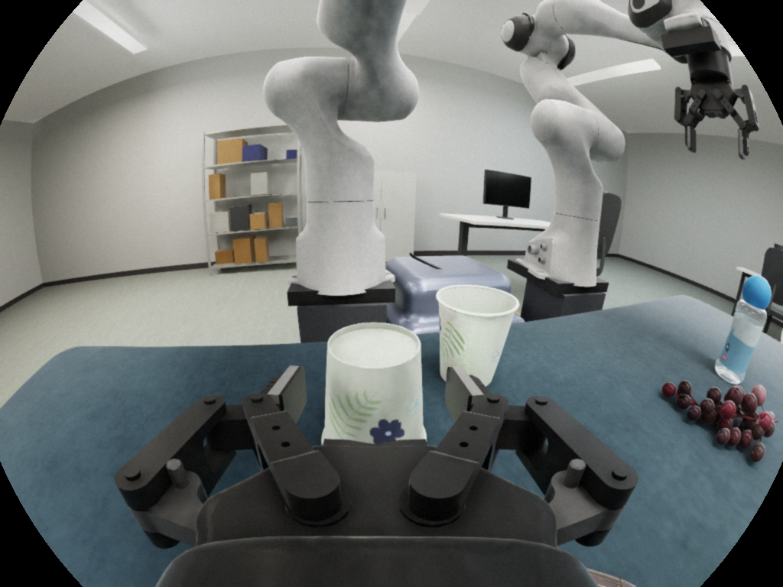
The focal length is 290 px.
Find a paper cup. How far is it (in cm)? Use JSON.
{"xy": [477, 319], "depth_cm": 22.2}
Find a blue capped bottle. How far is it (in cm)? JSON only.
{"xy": [716, 365], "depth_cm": 22.2}
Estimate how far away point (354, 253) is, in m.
0.44
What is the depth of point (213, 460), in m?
0.08
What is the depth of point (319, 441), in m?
0.19
